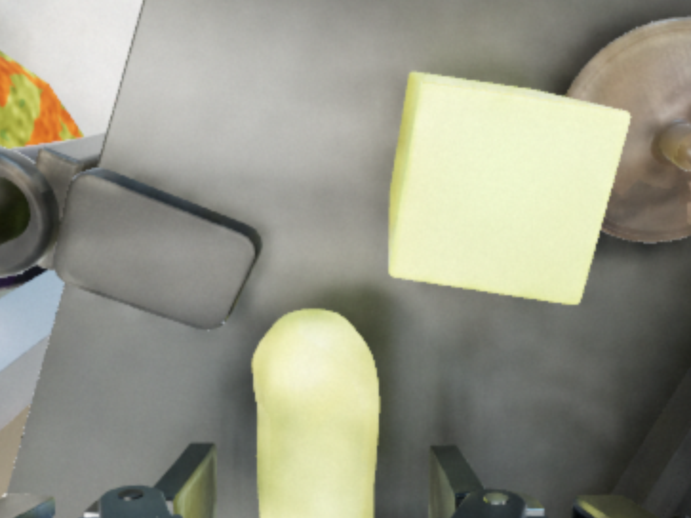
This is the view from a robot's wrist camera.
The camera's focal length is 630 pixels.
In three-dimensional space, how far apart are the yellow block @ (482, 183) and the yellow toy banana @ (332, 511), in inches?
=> 3.7
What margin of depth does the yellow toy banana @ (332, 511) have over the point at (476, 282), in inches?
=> 2.1
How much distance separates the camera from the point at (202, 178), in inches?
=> 6.2
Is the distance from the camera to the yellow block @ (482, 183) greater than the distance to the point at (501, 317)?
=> no
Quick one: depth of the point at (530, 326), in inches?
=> 6.4
